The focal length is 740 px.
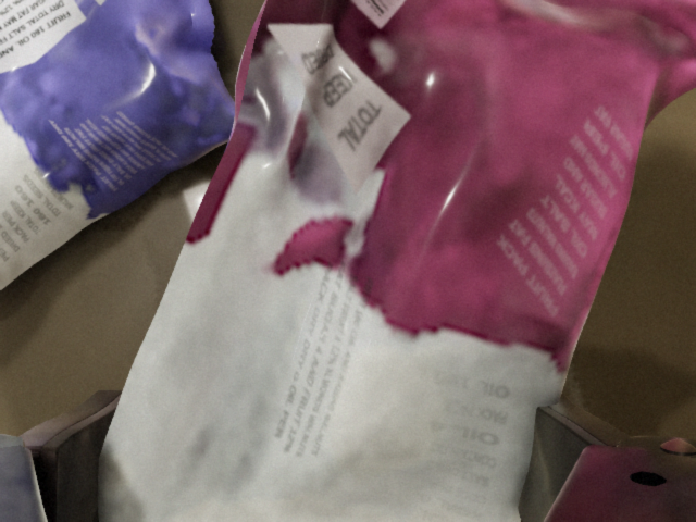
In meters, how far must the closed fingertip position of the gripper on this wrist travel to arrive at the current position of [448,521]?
0.024

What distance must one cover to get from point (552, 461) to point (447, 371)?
19 millimetres

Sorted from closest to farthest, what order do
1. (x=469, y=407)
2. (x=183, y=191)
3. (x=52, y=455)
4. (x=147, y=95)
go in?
(x=52, y=455), (x=469, y=407), (x=147, y=95), (x=183, y=191)

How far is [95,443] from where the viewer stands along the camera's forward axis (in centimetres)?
10.1

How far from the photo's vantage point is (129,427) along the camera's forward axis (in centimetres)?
10.2

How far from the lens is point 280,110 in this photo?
0.337 ft

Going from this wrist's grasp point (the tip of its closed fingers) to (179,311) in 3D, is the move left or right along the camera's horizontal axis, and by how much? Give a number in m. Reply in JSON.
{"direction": "left", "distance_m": 0.020}

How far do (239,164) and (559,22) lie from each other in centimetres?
4.9

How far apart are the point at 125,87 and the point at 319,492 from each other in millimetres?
118

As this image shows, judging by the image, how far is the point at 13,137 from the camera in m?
0.187

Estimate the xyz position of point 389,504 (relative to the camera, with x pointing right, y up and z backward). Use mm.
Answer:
(7, -39, -118)

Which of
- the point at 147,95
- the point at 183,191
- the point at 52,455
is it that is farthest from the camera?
the point at 183,191

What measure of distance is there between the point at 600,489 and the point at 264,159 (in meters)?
0.066

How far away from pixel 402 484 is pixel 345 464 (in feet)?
0.039

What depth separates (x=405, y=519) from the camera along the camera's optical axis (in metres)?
0.121

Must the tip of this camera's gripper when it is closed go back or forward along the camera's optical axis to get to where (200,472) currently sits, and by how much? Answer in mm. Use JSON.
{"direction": "back", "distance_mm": 23}

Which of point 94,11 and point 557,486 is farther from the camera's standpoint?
point 94,11

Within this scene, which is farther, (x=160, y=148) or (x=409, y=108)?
(x=160, y=148)

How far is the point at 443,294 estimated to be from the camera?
0.333 feet

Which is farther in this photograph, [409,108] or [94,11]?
[94,11]

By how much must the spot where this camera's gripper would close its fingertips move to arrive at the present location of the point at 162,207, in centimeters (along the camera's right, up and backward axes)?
(-4.9, 4.7, -7.7)

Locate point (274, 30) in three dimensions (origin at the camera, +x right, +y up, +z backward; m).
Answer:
(-0.010, 0.031, -0.100)

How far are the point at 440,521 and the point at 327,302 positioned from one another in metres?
0.045

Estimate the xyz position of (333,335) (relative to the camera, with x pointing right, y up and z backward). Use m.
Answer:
(-0.002, -0.011, -0.107)

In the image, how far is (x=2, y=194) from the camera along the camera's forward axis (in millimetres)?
183

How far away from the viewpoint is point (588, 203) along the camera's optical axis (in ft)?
0.335

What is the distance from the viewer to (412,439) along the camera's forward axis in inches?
4.26
